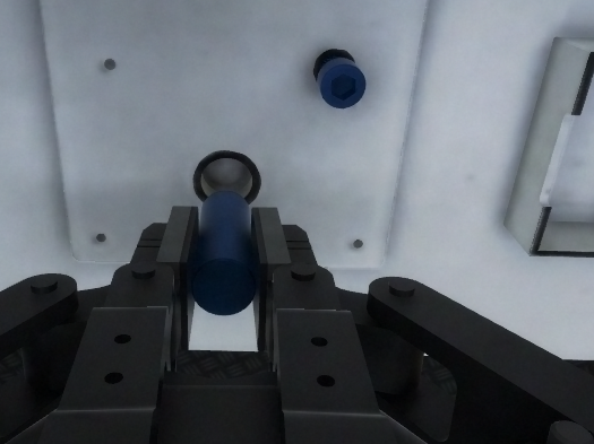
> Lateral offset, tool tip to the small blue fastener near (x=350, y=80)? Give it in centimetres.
3.5 cm right
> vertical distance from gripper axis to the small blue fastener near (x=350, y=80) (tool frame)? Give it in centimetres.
4.2 cm up
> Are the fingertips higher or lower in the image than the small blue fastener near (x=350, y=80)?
lower
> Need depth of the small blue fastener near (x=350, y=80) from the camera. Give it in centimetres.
15.8 cm
